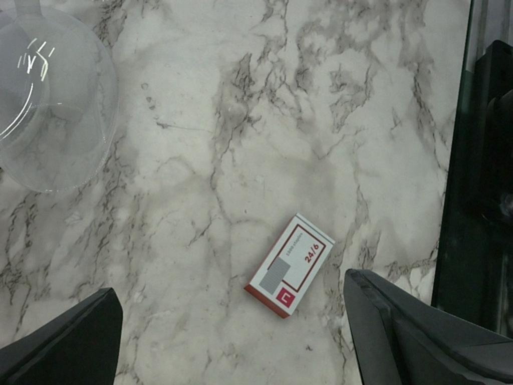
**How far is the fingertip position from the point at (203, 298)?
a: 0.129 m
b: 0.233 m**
b

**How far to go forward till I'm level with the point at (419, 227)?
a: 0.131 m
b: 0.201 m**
b

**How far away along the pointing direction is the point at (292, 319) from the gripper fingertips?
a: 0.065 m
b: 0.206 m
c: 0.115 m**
c

